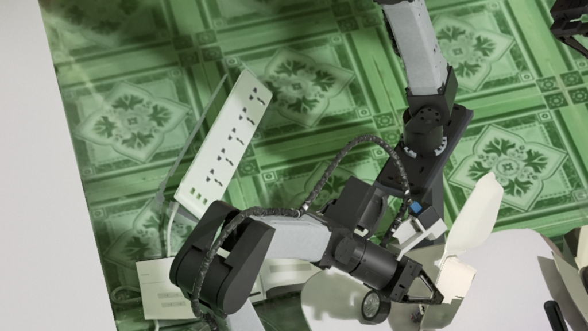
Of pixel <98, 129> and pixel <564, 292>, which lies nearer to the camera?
pixel <564, 292>
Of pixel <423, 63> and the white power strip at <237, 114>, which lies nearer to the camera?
pixel <423, 63>
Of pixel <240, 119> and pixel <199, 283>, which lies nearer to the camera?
pixel <199, 283>
